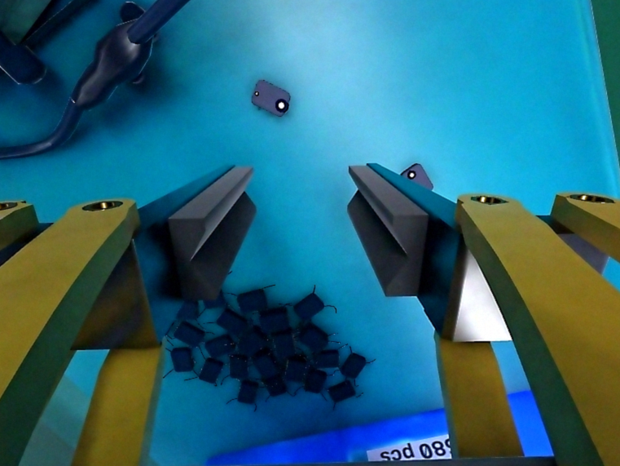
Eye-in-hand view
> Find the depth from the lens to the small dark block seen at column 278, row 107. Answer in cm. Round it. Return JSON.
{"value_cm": 16}
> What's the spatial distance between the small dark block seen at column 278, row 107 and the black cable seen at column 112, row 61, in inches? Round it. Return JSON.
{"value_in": 3}
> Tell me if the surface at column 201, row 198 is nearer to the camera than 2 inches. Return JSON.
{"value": false}
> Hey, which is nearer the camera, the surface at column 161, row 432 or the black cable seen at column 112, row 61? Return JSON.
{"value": "black cable seen at column 112, row 61"}
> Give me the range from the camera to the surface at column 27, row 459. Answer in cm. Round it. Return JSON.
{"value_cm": 25}
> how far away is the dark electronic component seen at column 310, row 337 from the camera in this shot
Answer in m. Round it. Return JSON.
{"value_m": 0.20}
